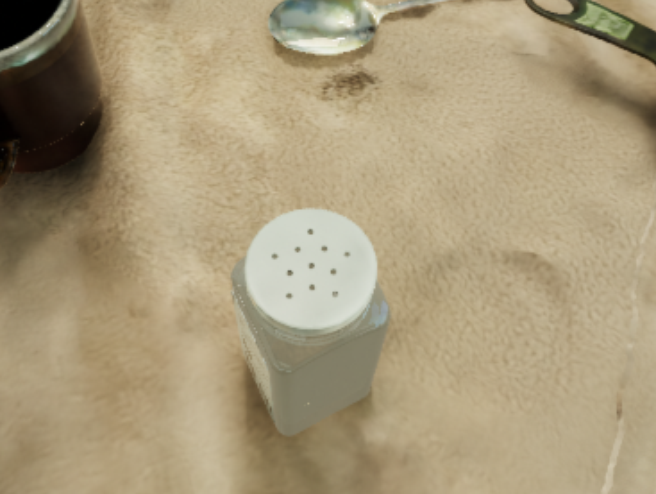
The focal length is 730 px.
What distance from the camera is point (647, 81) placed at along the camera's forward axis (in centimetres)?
38.0

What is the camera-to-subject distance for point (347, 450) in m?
0.293

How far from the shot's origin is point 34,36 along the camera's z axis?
0.270 metres

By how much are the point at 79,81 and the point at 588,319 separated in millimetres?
241

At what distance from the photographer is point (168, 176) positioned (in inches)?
13.49

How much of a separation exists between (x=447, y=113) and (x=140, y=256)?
0.167 metres

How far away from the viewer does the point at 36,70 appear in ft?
0.925

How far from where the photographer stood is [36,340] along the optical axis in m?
0.310

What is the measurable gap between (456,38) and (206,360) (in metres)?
0.216

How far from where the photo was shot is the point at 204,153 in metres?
0.353

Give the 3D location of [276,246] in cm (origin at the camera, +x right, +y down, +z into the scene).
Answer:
(-1.5, -0.1, 21.9)

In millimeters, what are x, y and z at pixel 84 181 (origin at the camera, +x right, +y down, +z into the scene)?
(-111, -31, 342)

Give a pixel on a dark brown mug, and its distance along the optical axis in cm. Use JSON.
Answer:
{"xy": [20, 2], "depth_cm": 32.9}

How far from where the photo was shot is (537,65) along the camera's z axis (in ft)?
1.270

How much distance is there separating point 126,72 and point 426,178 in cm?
15.6
